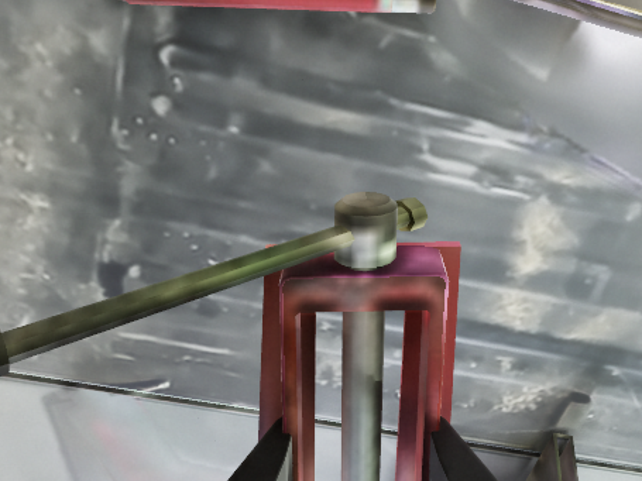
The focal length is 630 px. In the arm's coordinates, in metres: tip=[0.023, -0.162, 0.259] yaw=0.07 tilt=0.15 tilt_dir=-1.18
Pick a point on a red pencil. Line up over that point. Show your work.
Red pencil: at (378, 4)
Spot straight below the gripper: (340, 105)
Error right in the picture ≈ 0.014 m
Error up in the picture ≈ 0.042 m
Picture right, in the arm's axes = (cos(yaw), sin(yaw)) = (cos(0.07), sin(0.07)) = (0.998, 0.070)
Picture up, in the arm's axes = (-sin(yaw), cos(yaw)) = (-0.070, 0.998)
Move = error right * picture right + error up * picture up = 0.014 * (0.998, 0.070) + 0.042 * (-0.070, 0.998) = (0.011, 0.043) m
New position = tip + move = (0.023, -0.162) + (0.011, 0.043) = (0.034, -0.119) m
Length of the move = sqrt(0.011^2 + 0.043^2) = 0.044 m
Lined up to begin with (within 0.02 m)? 0.044 >= 0.02, so no
